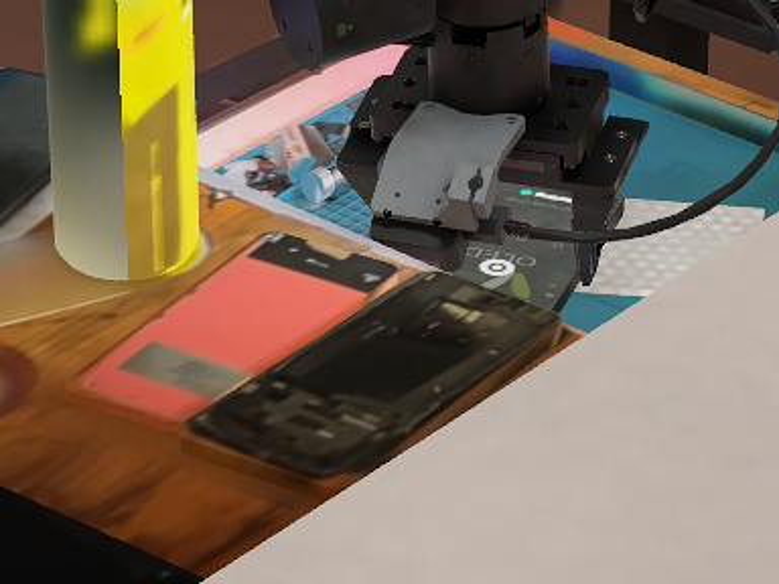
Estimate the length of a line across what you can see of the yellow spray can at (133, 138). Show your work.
Actual span: about 6.5 cm
Edge pixels: (49, 141), (196, 136)
Span in pixels = sqrt((196 - 49)^2 + (141 - 136)^2) = 147 px
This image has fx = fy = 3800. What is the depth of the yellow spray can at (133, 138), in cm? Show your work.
Distance from the camera = focal length * actual span / span in pixels = 3800 * 6.5 / 147 = 168.0 cm
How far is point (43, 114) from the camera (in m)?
1.819
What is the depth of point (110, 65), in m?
1.645
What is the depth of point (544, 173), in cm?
177.7
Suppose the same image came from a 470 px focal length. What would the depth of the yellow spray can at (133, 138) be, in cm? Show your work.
Distance from the camera = focal length * actual span / span in pixels = 470 * 6.5 / 147 = 20.8 cm
